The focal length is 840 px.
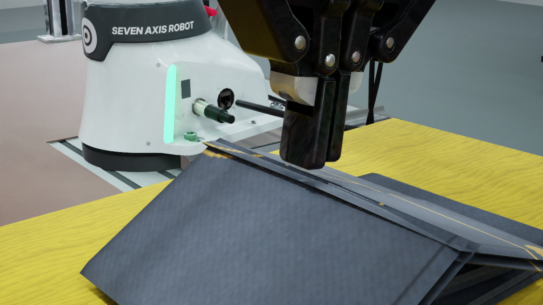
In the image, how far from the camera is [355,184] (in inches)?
15.28

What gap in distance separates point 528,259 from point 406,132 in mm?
281

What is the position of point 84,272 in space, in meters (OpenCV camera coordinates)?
(-0.084, 0.054, 0.377)

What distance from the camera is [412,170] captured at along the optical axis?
1.753 ft

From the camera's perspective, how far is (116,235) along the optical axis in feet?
1.259

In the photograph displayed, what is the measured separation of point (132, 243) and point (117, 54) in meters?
0.452

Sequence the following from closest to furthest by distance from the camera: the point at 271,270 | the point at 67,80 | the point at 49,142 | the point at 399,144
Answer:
the point at 271,270 < the point at 399,144 < the point at 49,142 < the point at 67,80

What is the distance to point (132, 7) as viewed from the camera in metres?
0.780

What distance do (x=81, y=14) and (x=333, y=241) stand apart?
0.566 m

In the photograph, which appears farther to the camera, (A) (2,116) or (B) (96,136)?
(A) (2,116)

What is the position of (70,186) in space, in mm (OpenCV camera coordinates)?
(-185, 32, 777)

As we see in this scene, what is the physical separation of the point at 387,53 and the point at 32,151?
611 mm

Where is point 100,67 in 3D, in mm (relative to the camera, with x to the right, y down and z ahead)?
(-165, -82, 811)

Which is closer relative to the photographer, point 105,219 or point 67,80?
point 105,219

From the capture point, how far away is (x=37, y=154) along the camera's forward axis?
868mm

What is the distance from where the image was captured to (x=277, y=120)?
0.886 metres

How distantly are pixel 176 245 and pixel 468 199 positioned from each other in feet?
0.655

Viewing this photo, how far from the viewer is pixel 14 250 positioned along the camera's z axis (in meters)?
0.424

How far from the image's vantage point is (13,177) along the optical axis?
80.3cm

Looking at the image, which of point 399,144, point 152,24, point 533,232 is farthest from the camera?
point 152,24

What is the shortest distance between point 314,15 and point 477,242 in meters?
0.105

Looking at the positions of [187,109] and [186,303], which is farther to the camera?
[187,109]

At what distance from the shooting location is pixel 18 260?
41.3 centimetres
